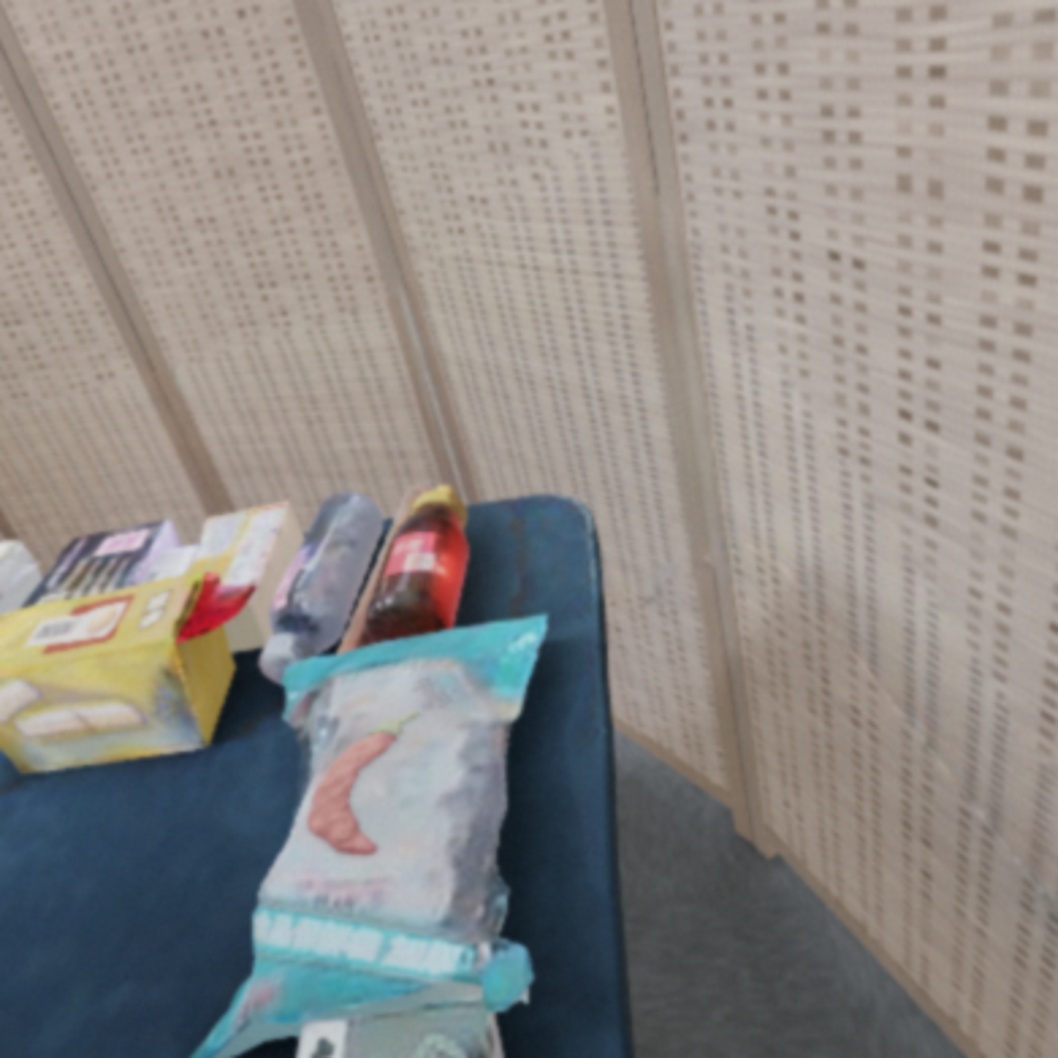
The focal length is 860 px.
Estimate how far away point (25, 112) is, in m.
1.245
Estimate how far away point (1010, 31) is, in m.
0.441
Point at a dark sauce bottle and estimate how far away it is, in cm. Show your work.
Position in the image: (440, 560)
Edges: (382, 567), (461, 585)
Apparent size = √((461 - 382)² + (585 - 567)²) = 81 px
Real size ≈ 5.4 cm
Depth = focal length × real size / apparent size = 860 × 5.4 / 81 = 57.3 cm
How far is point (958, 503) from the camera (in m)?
0.609
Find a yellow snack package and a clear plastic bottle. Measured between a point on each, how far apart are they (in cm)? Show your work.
Yellow snack package: pixel (85, 682), depth ≈ 52.6 cm
Clear plastic bottle: pixel (313, 611), depth ≈ 57.2 cm
Gap across the image ≈ 13.4 cm
Depth gap = 57.2 - 52.6 = 4.6 cm
Distance = √(gap across the image² + depth gap²) = √(13.4² + 4.6²) = 14.2 cm
